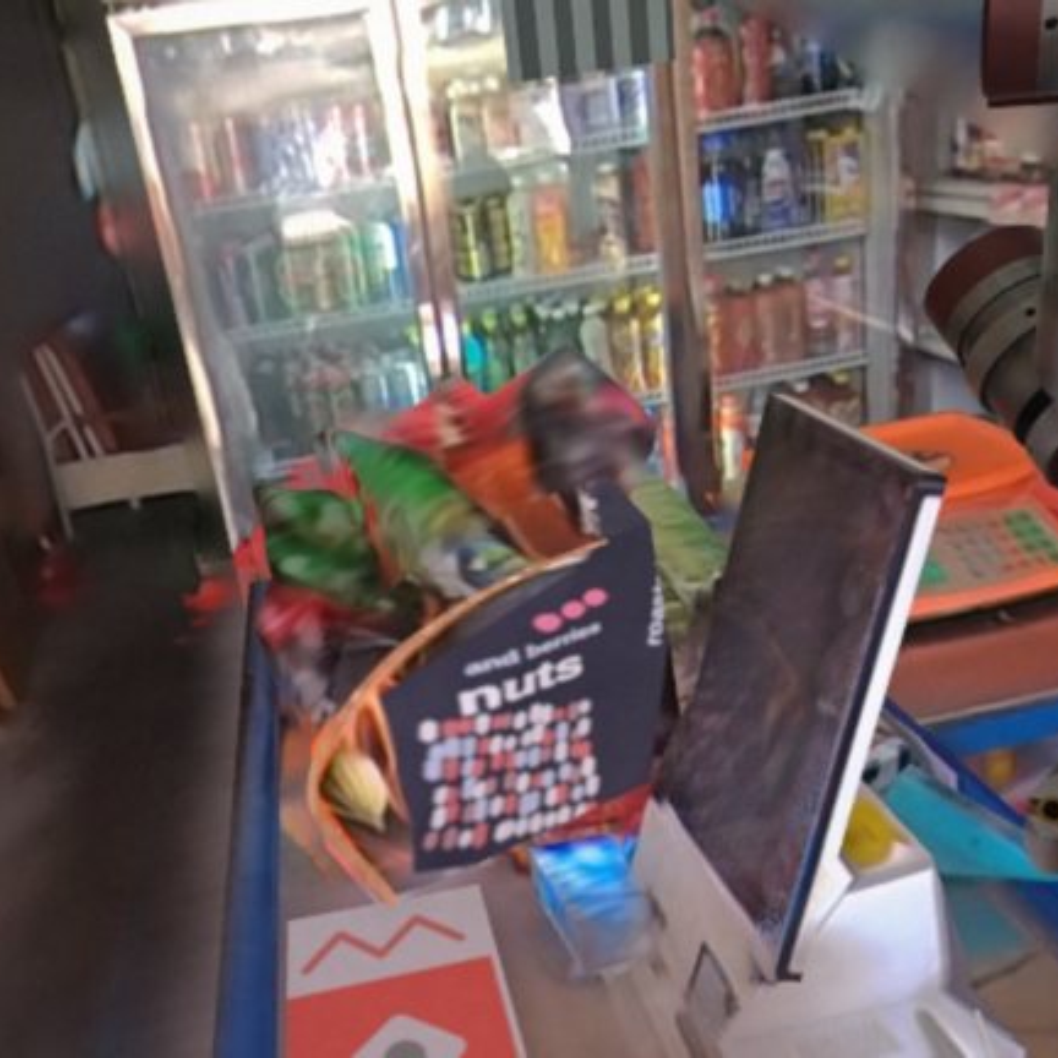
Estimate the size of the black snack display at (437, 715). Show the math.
Real size ≈ 29.9 cm
Edges: (308, 778), (663, 607)
Size in the image = √((663 − 308)² + (778 − 607)²) = 394 px
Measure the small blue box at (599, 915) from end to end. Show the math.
Real size ≈ 8.7 cm
Edges: (563, 842), (623, 962)
Size in the image = √((623 − 563)² + (962 − 842)²) = 134 px
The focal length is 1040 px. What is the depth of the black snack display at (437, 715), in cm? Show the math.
Distance = focal length × real size ÷ size in the image = 1040 × 29.9 ÷ 394 = 78.9 cm
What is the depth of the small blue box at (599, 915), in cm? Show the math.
Distance = focal length × real size ÷ size in the image = 1040 × 8.7 ÷ 134 = 67.5 cm
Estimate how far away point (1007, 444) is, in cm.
117.7
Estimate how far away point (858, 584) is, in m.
0.48
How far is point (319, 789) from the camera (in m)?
0.78
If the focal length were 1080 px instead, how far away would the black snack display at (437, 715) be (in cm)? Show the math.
Distance = focal length × real size ÷ size in the image = 1080 × 29.9 ÷ 394 = 82.0 cm
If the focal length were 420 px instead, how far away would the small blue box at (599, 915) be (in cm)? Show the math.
Distance = focal length × real size ÷ size in the image = 420 × 8.7 ÷ 134 = 27.3 cm
